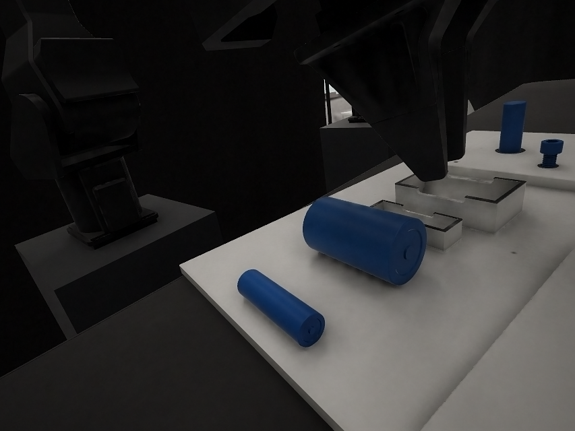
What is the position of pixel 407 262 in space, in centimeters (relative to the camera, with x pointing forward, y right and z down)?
(15.9, 5.8, 2.3)

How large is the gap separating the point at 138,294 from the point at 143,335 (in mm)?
116

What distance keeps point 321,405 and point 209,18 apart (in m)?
0.12

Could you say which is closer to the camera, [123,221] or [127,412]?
[127,412]

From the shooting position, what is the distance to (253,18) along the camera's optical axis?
0.11m

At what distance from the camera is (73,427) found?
124mm

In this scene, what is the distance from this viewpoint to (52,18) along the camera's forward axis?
23.2 cm

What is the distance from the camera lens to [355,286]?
16.6 centimetres

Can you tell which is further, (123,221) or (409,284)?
(123,221)

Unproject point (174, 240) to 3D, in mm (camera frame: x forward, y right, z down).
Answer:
(287, -99, 22)

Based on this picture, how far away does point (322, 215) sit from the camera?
0.587ft

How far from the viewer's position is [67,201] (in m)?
0.28

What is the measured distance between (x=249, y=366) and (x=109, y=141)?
0.23 m

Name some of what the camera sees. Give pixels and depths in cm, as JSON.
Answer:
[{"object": "small blue fastener", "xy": [551, 145], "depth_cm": 23.5}, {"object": "thick blue cylinder", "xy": [371, 245], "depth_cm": 15.3}, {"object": "thin blue cylinder", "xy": [263, 288], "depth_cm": 15.1}, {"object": "blue peg", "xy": [510, 116], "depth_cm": 27.4}]

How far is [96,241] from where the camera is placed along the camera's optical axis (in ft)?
0.90

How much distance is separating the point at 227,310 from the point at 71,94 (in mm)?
185

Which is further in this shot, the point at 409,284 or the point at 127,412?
the point at 409,284

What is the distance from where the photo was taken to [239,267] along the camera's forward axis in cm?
19.9
